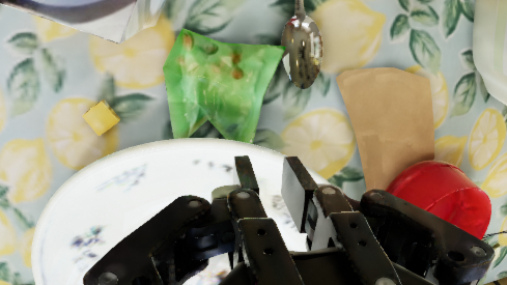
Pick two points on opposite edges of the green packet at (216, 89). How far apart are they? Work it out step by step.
Physical span ≈ 8.6 cm
Endpoints: (164, 80), (263, 98)
Apparent span = √((263 - 164)² + (98 - 80)²) = 101 px
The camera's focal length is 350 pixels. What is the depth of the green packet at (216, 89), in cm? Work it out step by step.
Distance from the camera = focal length × physical span / apparent span = 350 × 8.6 / 101 = 29.8 cm
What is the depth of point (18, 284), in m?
0.397
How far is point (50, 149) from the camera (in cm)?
32.6
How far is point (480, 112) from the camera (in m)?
0.322
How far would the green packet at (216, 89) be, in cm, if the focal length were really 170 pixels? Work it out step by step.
Distance from the camera = focal length × physical span / apparent span = 170 × 8.6 / 101 = 14.5 cm
